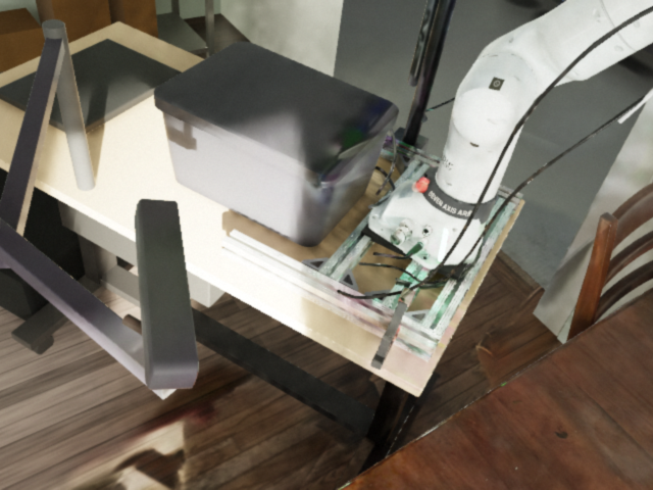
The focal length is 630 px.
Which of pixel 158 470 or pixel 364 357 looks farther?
pixel 158 470

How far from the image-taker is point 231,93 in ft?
3.830

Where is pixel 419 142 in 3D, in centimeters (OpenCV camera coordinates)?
(21.7, -23.8, 145.2)

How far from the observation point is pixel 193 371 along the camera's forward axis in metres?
0.440

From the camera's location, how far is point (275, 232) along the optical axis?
121.2 centimetres

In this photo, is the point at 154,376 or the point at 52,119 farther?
the point at 52,119

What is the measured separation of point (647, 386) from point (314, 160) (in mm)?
694

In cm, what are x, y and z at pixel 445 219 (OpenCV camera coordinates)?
(20.9, -4.4, 110.0)

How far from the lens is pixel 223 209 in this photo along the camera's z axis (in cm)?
124.1

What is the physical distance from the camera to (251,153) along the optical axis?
1.091 meters

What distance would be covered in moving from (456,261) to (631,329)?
14.05 inches

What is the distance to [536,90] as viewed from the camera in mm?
948

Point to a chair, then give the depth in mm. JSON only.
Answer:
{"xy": [588, 308], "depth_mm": 1193}

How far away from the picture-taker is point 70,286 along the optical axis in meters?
0.622

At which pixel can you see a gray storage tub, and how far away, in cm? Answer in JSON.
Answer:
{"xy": [310, 123], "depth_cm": 113.4}

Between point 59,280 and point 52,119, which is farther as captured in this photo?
point 52,119

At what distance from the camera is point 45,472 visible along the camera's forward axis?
5.294 feet

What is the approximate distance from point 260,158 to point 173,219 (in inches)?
22.97

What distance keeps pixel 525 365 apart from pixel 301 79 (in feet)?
4.172
